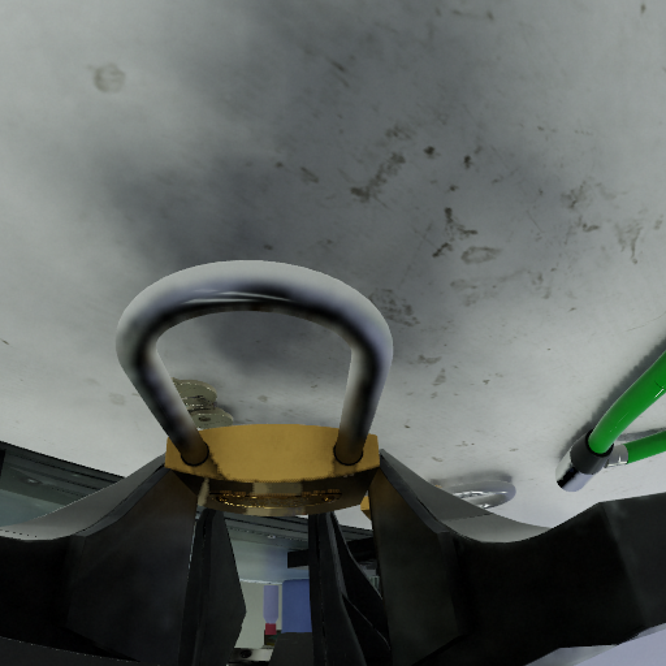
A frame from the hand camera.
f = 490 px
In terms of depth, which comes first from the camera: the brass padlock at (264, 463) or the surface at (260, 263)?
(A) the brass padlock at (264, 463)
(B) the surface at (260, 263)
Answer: B
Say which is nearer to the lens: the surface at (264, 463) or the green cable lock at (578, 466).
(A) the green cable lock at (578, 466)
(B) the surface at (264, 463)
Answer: B
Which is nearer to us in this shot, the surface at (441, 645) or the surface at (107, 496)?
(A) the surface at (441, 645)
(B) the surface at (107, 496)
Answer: A
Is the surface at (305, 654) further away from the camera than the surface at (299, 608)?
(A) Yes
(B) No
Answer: B
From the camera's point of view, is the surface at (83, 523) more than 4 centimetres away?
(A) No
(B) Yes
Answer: B
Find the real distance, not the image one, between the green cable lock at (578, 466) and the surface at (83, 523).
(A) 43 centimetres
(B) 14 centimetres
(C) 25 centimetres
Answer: C
